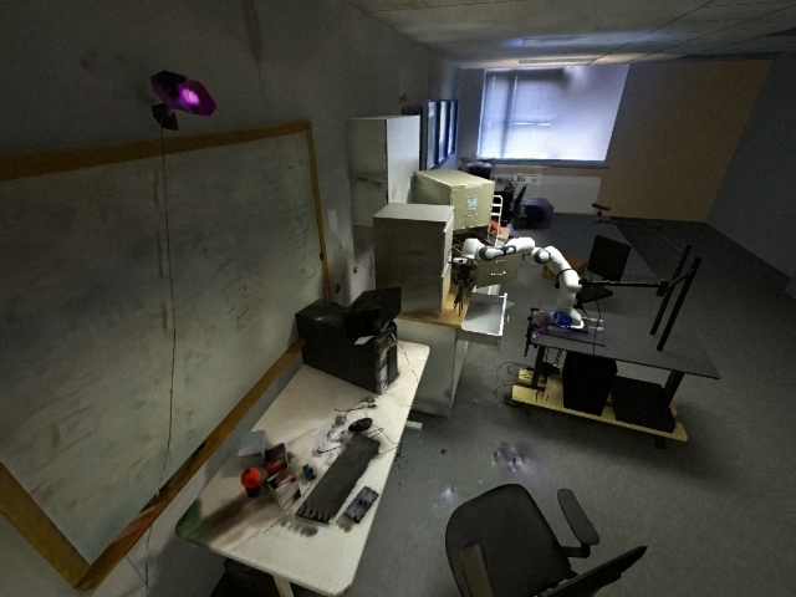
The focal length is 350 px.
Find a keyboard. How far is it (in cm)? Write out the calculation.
Position in the image: (311, 509)
Endpoints: (312, 519), (371, 438)
Size in pixels = √((371 − 312)² + (519 − 438)²) = 100 px
True size ≈ 44.5 cm
Depth = focal length × true size / size in pixels = 350 × 44.5 / 100 = 155.8 cm
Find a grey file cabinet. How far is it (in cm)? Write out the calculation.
Position in the image: (414, 254)
Endpoints: (408, 313), (414, 204)
Size in pixels = √((414 − 408)² + (313 − 204)²) = 109 px
True size ≈ 76.2 cm
Depth = focal length × true size / size in pixels = 350 × 76.2 / 109 = 244.7 cm
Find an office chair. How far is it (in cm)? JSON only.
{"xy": [499, 520], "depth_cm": 169.8}
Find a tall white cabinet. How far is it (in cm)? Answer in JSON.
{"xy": [411, 132], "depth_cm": 302.7}
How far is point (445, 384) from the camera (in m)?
2.696
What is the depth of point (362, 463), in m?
1.680
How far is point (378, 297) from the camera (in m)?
1.965
